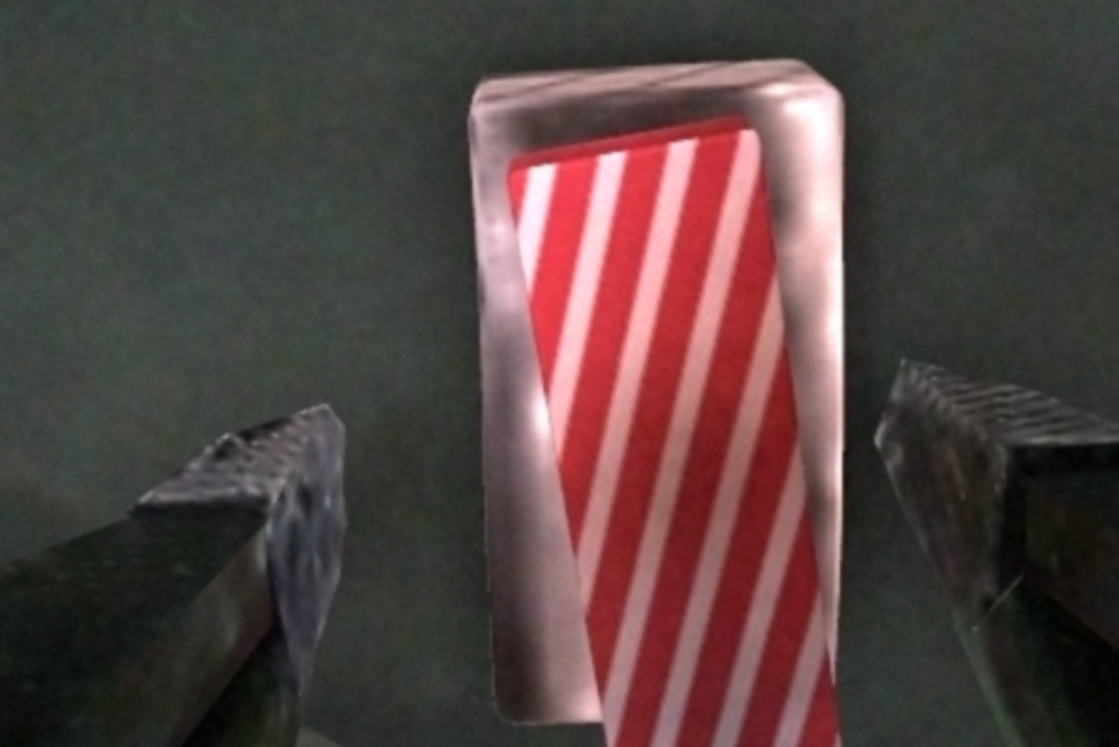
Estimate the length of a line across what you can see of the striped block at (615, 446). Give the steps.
Physical size ~ 3.7 cm
Edge pixels: (485, 452), (841, 437)
Size in the image = sqrt((841 - 485)**2 + (452 - 437)**2) = 356 px
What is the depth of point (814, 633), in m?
0.140
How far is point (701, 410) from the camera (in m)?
0.133
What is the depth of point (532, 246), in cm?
12.9
